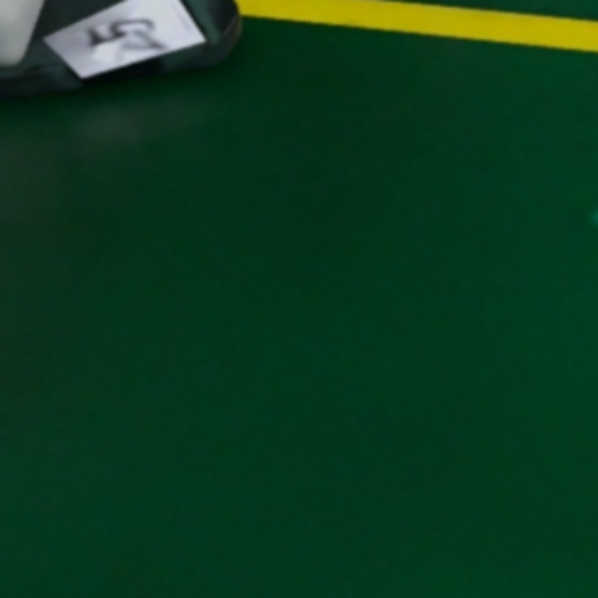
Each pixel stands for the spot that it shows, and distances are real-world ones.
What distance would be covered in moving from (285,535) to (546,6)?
0.769 ft

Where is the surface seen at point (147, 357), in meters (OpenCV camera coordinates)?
(-0.032, 0.012, 0.263)

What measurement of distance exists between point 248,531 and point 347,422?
0.034 meters

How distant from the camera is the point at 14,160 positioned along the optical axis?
31.8 centimetres

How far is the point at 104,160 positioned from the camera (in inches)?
12.60

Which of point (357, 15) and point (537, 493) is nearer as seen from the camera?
point (537, 493)

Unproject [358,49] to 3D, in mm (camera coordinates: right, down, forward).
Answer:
(18, -75, 373)

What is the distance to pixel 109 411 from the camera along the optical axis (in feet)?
0.820

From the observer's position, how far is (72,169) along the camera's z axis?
31.6cm

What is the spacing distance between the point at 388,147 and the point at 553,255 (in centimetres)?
5.8

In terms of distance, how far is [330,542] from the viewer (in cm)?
22.8

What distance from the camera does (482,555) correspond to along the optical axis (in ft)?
0.746

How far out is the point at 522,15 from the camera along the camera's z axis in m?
0.395

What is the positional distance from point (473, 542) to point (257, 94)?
16.3cm

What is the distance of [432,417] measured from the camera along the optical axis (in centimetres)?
25.4

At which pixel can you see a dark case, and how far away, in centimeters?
(182, 38), 35.1 centimeters
